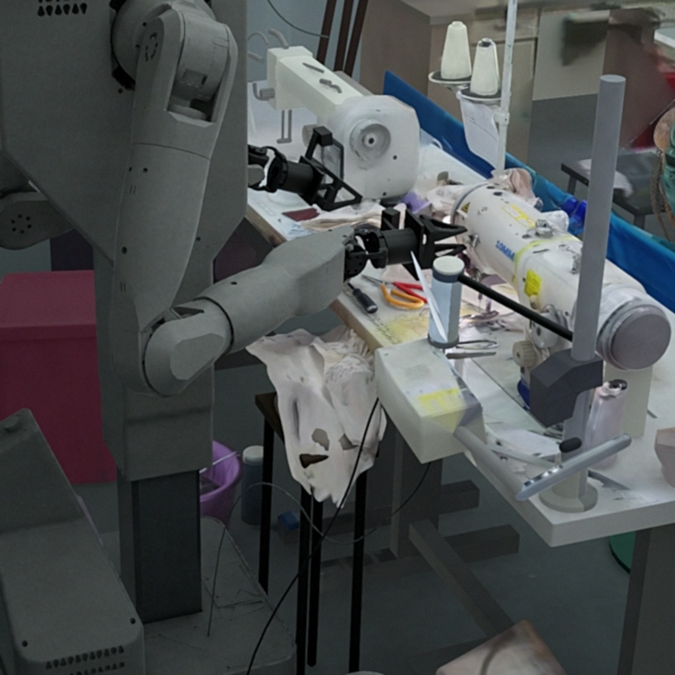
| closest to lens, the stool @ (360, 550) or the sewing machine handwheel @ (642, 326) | The sewing machine handwheel |
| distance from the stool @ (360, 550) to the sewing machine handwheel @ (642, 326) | 0.73 m |
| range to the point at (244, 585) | 2.92 m |
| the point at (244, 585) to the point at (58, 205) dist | 0.89 m |
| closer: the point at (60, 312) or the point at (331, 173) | The point at (331, 173) |
